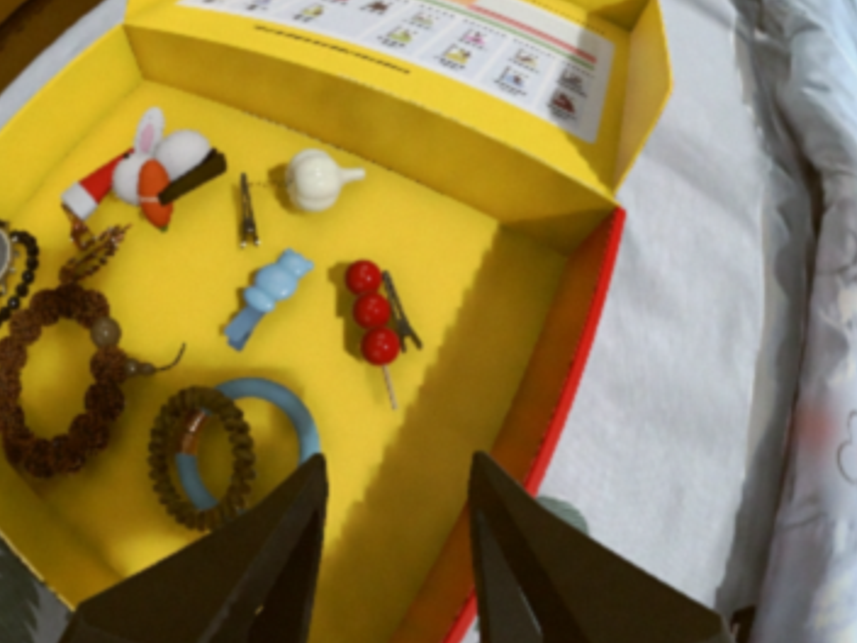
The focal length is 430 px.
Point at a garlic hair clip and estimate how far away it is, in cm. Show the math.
Position in the image: (315, 169)
Edges: (290, 199), (335, 160)
Apparent size = √((335 − 290)² + (199 − 160)²) = 60 px
Real size ≈ 3.0 cm
Distance = focal length × real size ÷ apparent size = 430 × 3.0 ÷ 60 = 21.5 cm
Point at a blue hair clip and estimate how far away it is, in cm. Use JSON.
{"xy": [266, 281], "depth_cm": 19.5}
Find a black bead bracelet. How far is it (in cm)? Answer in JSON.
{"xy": [27, 278], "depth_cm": 19.0}
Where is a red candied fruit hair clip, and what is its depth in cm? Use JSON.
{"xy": [368, 283], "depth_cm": 19.5}
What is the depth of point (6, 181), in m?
0.193
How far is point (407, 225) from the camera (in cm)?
22.7
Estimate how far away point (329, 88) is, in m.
0.203
